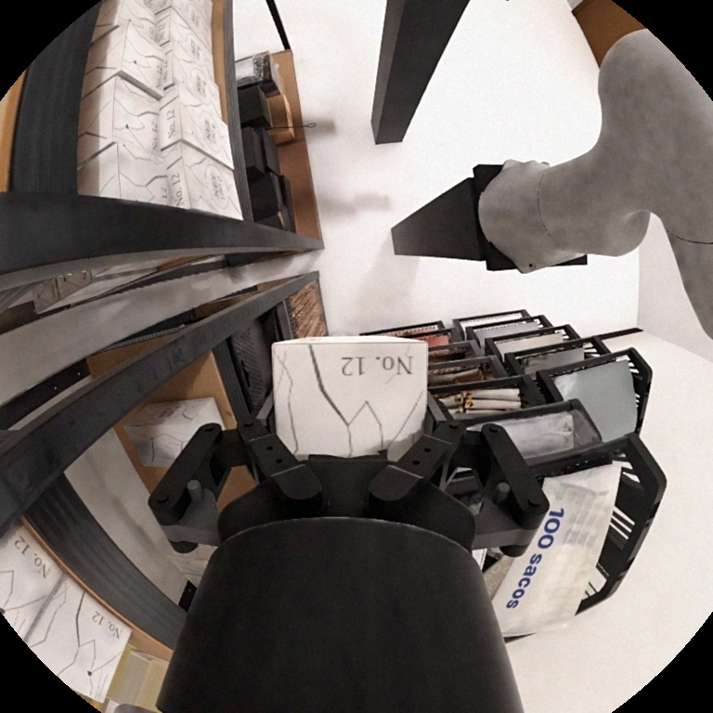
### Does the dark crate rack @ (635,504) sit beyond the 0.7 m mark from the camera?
no

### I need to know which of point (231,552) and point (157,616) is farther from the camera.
point (157,616)

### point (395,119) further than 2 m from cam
no

